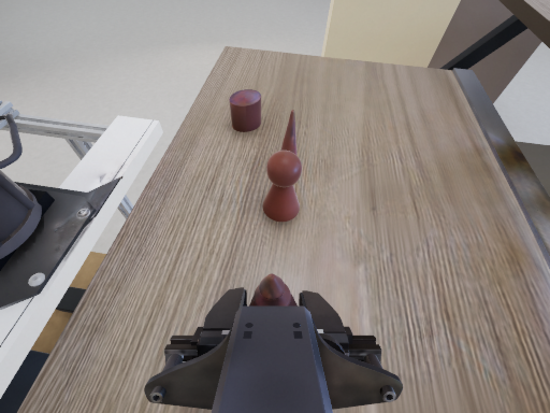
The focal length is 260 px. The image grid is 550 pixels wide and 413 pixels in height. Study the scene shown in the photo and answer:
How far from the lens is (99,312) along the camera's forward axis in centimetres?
20.9

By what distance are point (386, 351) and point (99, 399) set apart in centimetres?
20.6

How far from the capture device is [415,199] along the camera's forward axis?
0.953ft

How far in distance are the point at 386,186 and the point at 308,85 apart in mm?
221

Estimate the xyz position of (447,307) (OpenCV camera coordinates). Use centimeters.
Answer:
(14.6, 8.5, 22.2)

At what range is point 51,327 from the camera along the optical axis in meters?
0.694

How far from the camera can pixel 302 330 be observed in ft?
0.284

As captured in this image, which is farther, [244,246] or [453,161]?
[453,161]

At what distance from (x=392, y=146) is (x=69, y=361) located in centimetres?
38.6

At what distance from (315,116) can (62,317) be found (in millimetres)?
832

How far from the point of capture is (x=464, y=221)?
0.276 metres

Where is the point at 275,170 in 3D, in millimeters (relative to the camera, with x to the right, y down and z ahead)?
(0, -30, 217)

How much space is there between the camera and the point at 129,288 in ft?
0.724

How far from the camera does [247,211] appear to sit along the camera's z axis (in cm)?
27.2

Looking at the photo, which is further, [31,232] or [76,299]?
[76,299]

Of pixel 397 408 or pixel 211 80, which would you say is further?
pixel 211 80

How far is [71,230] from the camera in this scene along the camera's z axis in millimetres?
254
